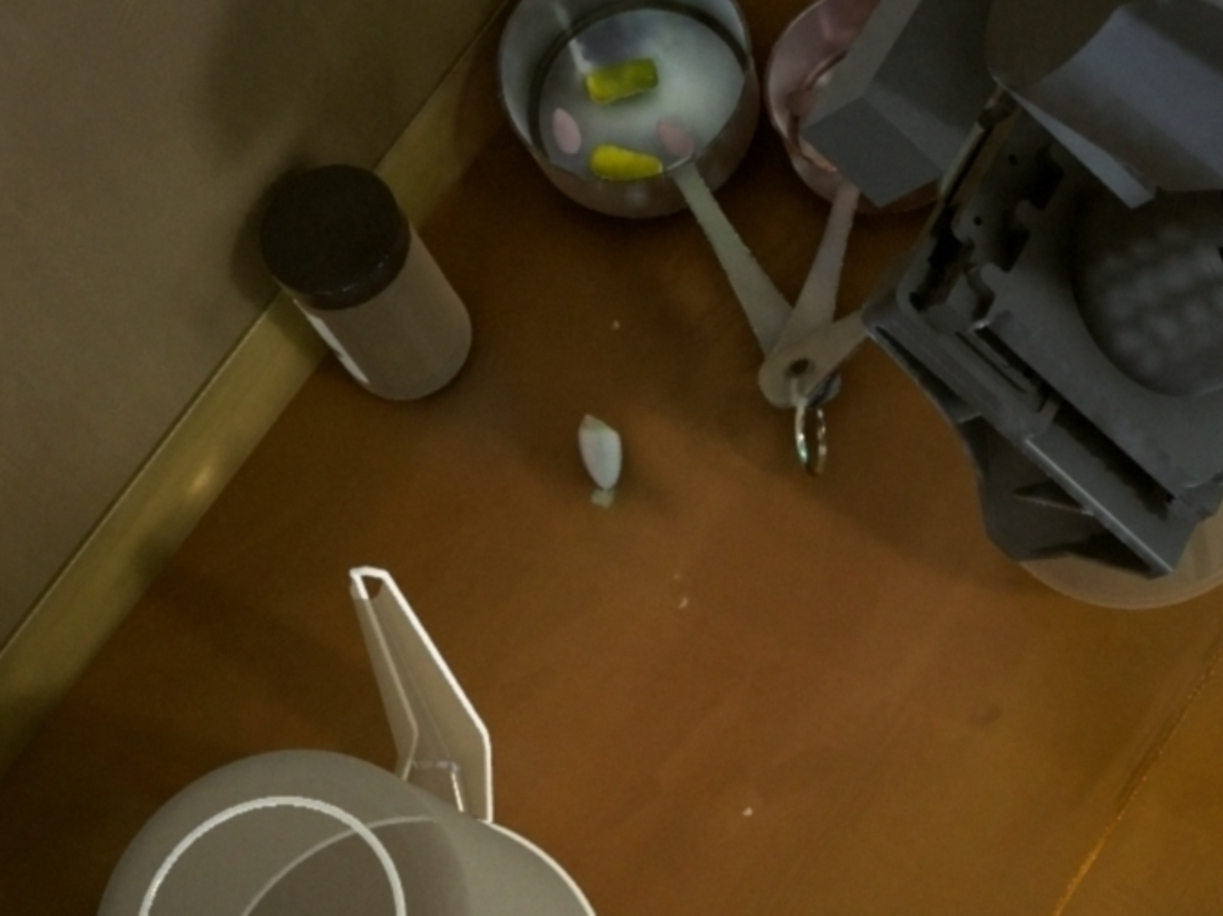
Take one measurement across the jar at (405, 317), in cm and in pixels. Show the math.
Physical size ≈ 4.2 cm
Edges: (340, 361), (451, 288)
Apparent size = sqrt((451 - 340)^2 + (361 - 288)^2) = 133 px
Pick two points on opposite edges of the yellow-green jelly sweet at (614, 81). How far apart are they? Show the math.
Physical size ≈ 2.4 cm
Edges: (588, 89), (656, 70)
Apparent size = sqrt((656 - 588)^2 + (89 - 70)^2) = 71 px
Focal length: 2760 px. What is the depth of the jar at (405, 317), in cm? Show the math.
Distance from the camera = focal length * physical size / apparent size = 2760 * 4.2 / 133 = 87.2 cm
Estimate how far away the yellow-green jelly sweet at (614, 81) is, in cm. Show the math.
Distance from the camera = focal length * physical size / apparent size = 2760 * 2.4 / 71 = 93.3 cm
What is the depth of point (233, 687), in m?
0.88
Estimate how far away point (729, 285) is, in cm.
90.4
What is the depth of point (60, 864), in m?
0.86
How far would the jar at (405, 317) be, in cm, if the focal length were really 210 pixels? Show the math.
Distance from the camera = focal length * physical size / apparent size = 210 * 4.2 / 133 = 6.6 cm
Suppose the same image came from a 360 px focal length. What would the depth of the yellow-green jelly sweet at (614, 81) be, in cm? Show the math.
Distance from the camera = focal length * physical size / apparent size = 360 * 2.4 / 71 = 12.2 cm
